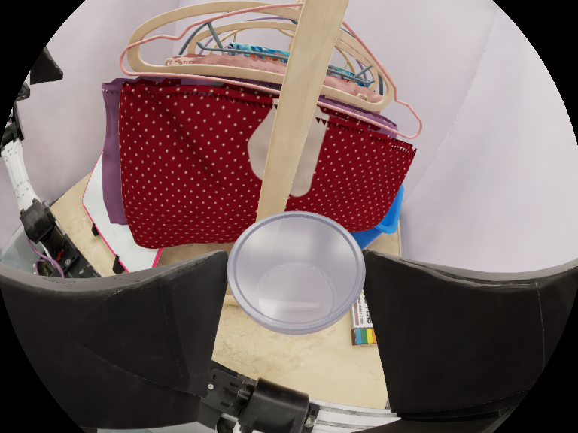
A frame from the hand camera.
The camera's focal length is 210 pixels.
### How far is the wooden clothes rack at (298,86) beyond where the jaws currently end, along the gripper axis?
approximately 70 mm

### I'd like the distance from the camera to the teal hanger at (270,56).
approximately 269 mm

### By how much, and which way, is the pink hanger at (150,39) off to the side of the gripper?
left: 144 mm

